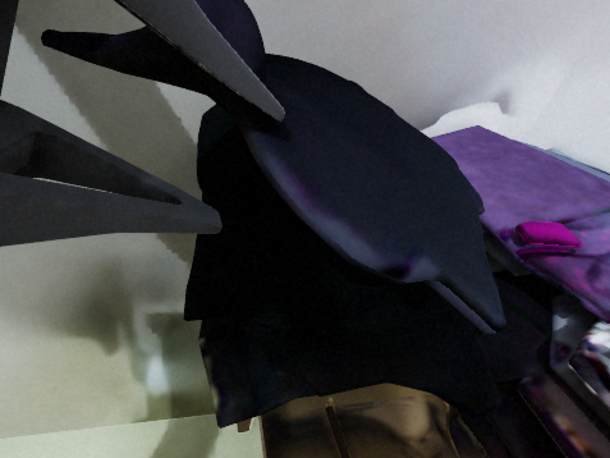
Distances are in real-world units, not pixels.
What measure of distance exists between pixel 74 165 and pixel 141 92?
365 mm

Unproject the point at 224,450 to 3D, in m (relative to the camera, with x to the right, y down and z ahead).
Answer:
(-0.276, 0.751, 0.876)

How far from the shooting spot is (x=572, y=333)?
0.285 m

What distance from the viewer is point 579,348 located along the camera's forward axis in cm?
24.1

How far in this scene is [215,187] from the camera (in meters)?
0.302

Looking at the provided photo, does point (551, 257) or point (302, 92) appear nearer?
point (302, 92)

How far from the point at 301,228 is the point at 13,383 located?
0.916 metres

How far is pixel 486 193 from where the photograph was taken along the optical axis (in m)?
0.363

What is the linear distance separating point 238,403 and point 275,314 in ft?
0.280

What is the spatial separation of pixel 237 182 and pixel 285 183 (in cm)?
21.6

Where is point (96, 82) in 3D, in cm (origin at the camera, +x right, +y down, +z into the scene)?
(-27.2, -18.7, 36.6)

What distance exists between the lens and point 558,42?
1.654ft

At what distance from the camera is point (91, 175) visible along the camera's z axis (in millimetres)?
93

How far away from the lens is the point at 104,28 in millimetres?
342

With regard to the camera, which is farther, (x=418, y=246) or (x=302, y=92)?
(x=302, y=92)

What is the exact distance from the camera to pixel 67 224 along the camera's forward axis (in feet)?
0.212

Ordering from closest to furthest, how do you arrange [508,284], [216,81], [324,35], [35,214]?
[35,214] → [216,81] → [508,284] → [324,35]
